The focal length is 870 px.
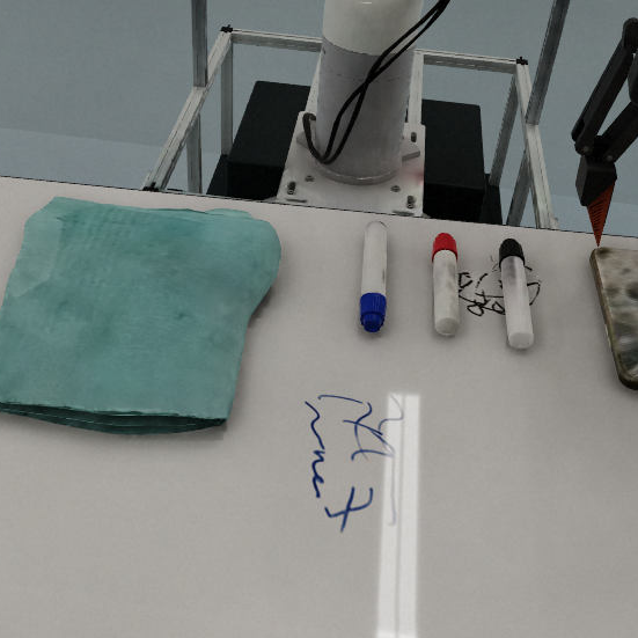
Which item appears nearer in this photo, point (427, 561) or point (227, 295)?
point (427, 561)

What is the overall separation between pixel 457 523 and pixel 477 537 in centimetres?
1.4

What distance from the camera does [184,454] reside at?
21.80 inches

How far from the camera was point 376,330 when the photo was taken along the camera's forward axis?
25.35 inches

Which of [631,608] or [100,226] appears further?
[100,226]

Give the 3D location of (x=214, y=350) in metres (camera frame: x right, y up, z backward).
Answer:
(-0.071, -0.021, -0.592)

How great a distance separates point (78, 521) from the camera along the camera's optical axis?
0.510 meters

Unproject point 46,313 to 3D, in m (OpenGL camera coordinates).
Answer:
(-0.190, 0.004, -0.610)

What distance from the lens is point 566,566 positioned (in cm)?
51.4

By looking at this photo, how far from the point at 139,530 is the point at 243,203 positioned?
1.129ft

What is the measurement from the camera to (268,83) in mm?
1537

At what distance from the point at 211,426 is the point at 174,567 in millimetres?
106

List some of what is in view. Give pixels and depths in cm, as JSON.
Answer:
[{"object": "green towel", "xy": [165, 351], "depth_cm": 57.9}, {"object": "red-capped marker", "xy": [449, 327], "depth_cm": 65.2}, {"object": "blue-capped marker", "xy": [375, 284], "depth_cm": 66.4}, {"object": "black-capped marker", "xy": [515, 268], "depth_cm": 69.3}]

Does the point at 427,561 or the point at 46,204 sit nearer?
the point at 427,561

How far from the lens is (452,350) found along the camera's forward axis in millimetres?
646

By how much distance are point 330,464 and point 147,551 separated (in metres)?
0.126

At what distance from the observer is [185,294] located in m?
0.621

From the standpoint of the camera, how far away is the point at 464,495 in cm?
54.7
